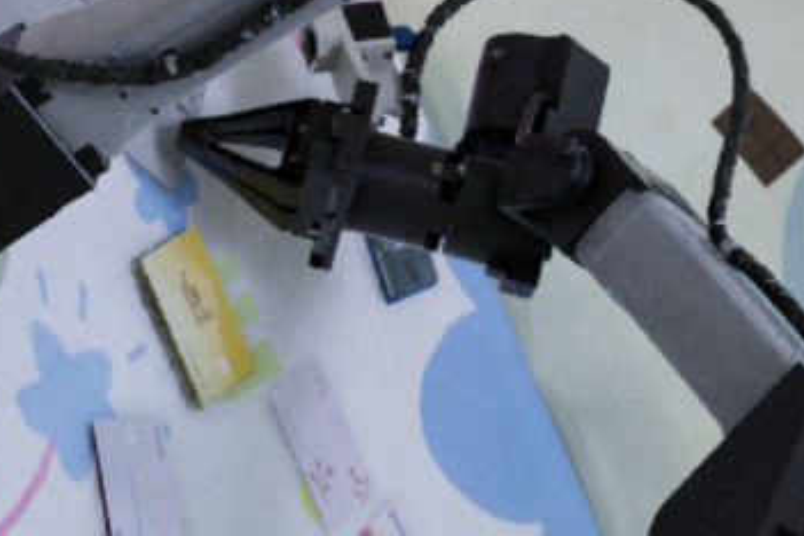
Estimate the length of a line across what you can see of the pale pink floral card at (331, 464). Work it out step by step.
Physical span ≈ 8.6 cm
Endpoints: (293, 375), (353, 515)
Apparent span = √((353 − 293)² + (515 − 375)²) = 152 px
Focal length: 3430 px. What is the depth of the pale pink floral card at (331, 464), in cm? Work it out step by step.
Depth = focal length × physical span ÷ apparent span = 3430 × 8.6 ÷ 152 = 194.1 cm
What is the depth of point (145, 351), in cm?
184.7
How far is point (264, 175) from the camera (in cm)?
185.5
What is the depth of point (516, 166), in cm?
182.7
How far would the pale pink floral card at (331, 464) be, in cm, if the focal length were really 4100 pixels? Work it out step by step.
Depth = focal length × physical span ÷ apparent span = 4100 × 8.6 ÷ 152 = 232.0 cm
